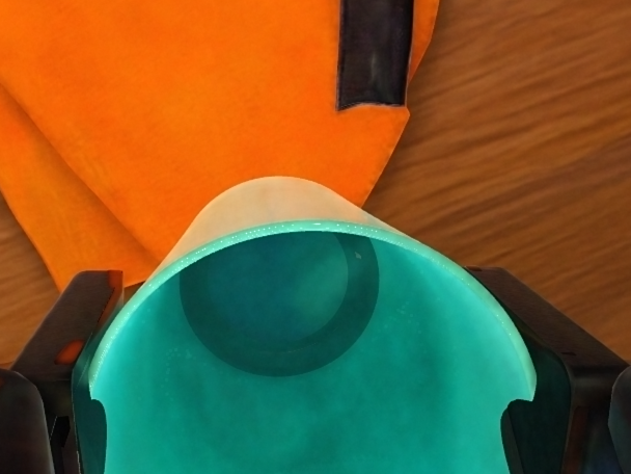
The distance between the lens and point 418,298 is 11.2 centimeters.
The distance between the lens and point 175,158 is 20.6 centimeters.
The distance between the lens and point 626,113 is 23.3 centimeters.
